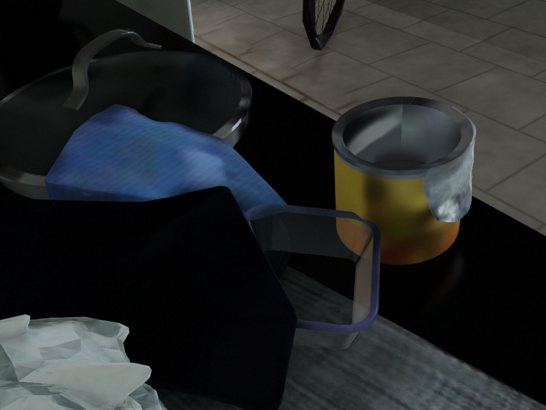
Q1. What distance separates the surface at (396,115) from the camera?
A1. Somewhere near 366 millimeters.

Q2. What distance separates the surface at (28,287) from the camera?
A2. Somewhere near 339 millimeters.

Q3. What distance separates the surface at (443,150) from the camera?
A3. Somewhere near 364 millimeters.

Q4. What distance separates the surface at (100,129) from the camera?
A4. Somewhere near 419 millimeters.

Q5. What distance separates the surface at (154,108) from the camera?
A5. Somewhere near 460 millimeters.

